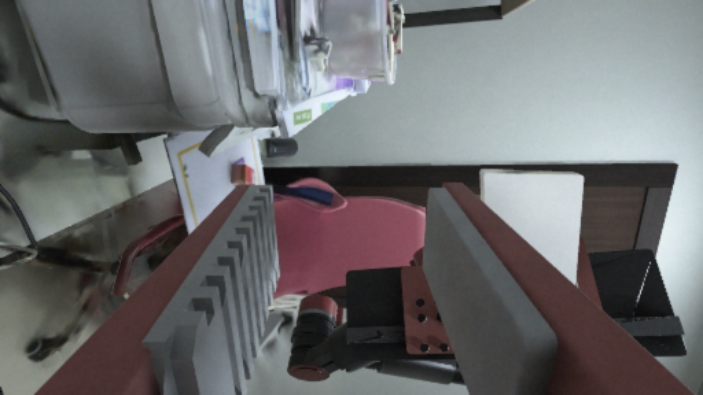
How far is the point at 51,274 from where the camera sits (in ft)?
3.83

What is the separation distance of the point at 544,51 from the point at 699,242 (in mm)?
998

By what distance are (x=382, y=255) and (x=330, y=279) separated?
225 millimetres

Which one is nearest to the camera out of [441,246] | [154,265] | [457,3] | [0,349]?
[441,246]

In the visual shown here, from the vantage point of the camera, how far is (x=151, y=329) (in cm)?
3.3

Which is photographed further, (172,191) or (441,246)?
(172,191)

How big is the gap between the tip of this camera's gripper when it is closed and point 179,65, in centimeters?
25.9

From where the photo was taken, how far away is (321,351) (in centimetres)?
49.1

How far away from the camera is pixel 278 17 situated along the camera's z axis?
26.5 cm

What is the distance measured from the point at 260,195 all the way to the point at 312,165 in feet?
5.37

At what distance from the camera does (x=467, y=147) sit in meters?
1.52

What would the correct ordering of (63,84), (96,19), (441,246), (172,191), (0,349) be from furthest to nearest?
(172,191), (0,349), (63,84), (96,19), (441,246)

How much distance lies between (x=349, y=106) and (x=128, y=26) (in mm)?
1315

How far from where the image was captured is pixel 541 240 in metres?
0.09

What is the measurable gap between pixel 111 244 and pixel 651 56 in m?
2.00

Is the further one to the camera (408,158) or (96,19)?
(408,158)

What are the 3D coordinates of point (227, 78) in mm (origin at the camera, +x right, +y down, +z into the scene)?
(-97, -92, 285)

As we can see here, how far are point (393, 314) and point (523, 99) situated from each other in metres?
1.46

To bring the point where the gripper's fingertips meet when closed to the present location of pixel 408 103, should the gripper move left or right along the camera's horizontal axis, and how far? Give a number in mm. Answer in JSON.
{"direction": "right", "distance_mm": 234}

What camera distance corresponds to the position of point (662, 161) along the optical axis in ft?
4.57

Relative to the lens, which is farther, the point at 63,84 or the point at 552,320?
the point at 63,84

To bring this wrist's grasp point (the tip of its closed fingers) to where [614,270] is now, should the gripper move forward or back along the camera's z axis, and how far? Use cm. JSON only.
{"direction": "forward", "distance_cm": 8.7}

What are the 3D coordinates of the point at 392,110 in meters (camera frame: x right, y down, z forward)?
(0.169, -0.363, 1.527)

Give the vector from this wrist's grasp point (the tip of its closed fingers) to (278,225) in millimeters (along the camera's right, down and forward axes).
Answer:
(-265, 95, 1248)

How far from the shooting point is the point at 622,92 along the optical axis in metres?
1.34

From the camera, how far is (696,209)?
4.680 ft

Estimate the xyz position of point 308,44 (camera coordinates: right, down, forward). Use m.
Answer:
(-0.037, -0.130, 0.311)
